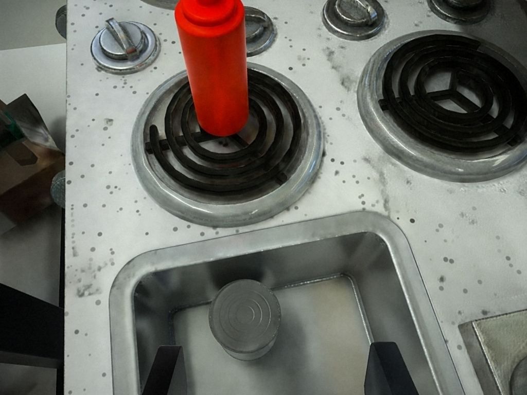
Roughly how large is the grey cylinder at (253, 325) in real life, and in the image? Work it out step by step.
Physical span: about 5.1 cm
Endpoints: (218, 291), (273, 345)
Span in pixels = sqrt((273 - 218)^2 + (345 - 291)^2) = 77 px
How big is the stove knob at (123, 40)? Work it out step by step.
Physical span: about 3.5 cm
Endpoints: (100, 34), (144, 47)
Span in pixels = sqrt((144 - 100)^2 + (47 - 34)^2) = 46 px
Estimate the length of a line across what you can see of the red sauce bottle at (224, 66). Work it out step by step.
Physical span: about 3.3 cm
Endpoints: (186, 68), (246, 66)
Span in pixels = sqrt((246 - 186)^2 + (68 - 66)^2) = 60 px
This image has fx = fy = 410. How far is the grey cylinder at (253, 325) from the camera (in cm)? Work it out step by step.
Depth = focal length * physical span / span in pixels = 410 * 5.1 / 77 = 27.2 cm
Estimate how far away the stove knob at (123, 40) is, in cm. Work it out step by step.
Depth = focal length * physical span / span in pixels = 410 * 3.5 / 46 = 31.2 cm
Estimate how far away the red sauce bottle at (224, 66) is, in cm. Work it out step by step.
Depth = focal length * physical span / span in pixels = 410 * 3.3 / 60 = 22.6 cm
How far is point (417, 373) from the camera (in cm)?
24.1
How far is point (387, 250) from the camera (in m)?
0.26
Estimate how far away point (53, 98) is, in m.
1.01
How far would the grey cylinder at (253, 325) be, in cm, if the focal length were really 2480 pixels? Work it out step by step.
Depth = focal length * physical span / span in pixels = 2480 * 5.1 / 77 = 164.3 cm
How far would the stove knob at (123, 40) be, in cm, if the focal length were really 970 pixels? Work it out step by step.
Depth = focal length * physical span / span in pixels = 970 * 3.5 / 46 = 73.8 cm
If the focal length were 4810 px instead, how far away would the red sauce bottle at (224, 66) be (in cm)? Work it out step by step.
Depth = focal length * physical span / span in pixels = 4810 * 3.3 / 60 = 264.6 cm
